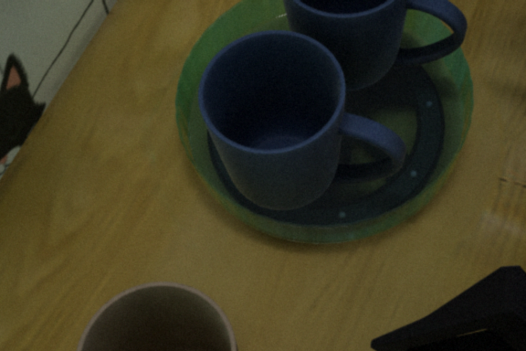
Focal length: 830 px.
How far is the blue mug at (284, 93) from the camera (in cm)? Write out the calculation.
Actual span ≈ 10.8 cm
Endpoints: (254, 32), (329, 184)
Span in pixels = √((329 − 254)² + (184 − 32)²) = 169 px
Distance = focal length × actual span / span in pixels = 830 × 10.8 / 169 = 53.0 cm
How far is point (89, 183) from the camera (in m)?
0.61
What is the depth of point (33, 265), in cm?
58.7
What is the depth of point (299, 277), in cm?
56.8
